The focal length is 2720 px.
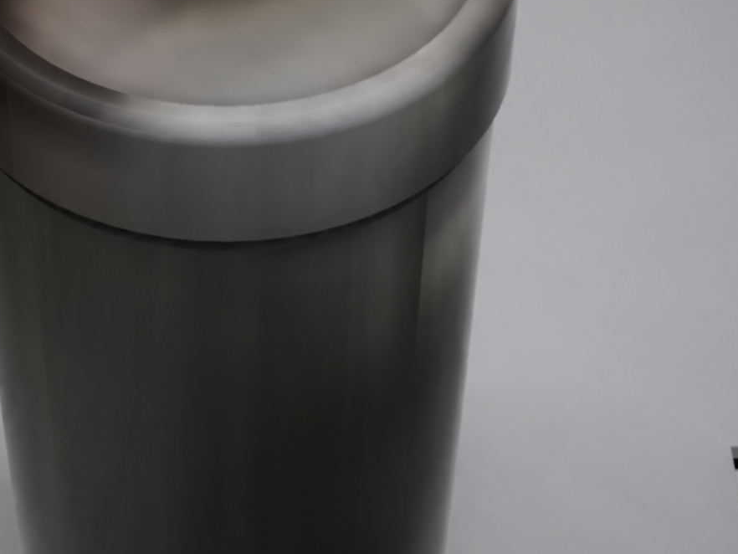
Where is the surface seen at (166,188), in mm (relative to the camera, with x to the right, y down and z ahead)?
(-29, -13, 395)

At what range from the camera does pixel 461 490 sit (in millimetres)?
584

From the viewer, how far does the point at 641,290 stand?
2.057 ft

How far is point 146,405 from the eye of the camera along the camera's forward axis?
43.5 cm

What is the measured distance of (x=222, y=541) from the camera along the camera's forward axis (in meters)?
0.46

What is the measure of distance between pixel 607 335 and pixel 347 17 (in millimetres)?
220

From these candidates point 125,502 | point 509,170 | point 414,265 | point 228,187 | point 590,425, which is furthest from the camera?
point 509,170

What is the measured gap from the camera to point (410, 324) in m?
0.44

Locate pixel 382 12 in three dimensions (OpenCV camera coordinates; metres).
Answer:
(0.002, -0.040, 0.412)

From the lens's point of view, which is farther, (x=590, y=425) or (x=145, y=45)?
(x=590, y=425)

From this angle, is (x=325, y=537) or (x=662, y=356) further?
(x=662, y=356)

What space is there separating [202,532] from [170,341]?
4.8cm

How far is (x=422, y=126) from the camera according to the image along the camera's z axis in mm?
400

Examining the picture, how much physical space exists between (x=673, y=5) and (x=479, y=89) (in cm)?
29.7

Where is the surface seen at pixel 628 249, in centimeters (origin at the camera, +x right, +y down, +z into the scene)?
(6.1, -0.6, 63.6)

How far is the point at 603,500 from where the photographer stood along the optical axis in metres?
0.58

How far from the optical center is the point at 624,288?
0.63m

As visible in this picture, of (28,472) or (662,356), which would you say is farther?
(662,356)

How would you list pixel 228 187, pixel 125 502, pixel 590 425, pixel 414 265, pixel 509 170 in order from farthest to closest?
1. pixel 509 170
2. pixel 590 425
3. pixel 125 502
4. pixel 414 265
5. pixel 228 187

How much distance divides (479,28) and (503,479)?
7.89 inches

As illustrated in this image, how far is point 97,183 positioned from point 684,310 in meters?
0.25

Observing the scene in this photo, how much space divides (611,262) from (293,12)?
0.23 metres

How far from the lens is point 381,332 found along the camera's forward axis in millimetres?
432
